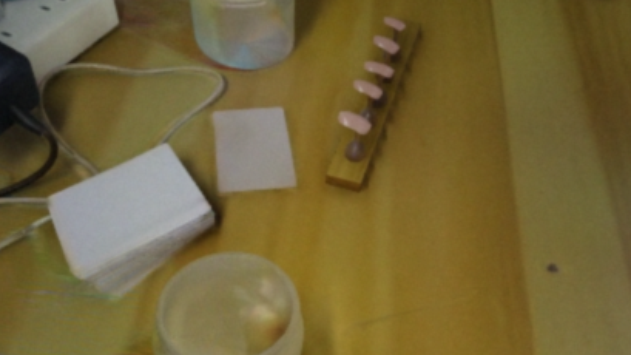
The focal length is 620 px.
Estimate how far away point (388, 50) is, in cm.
32.7
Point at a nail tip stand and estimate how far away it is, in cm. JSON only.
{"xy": [358, 152], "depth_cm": 30.1}
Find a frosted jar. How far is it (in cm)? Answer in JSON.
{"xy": [218, 329], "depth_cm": 22.4}
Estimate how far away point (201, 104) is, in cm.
33.7
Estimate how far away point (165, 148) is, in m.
0.289
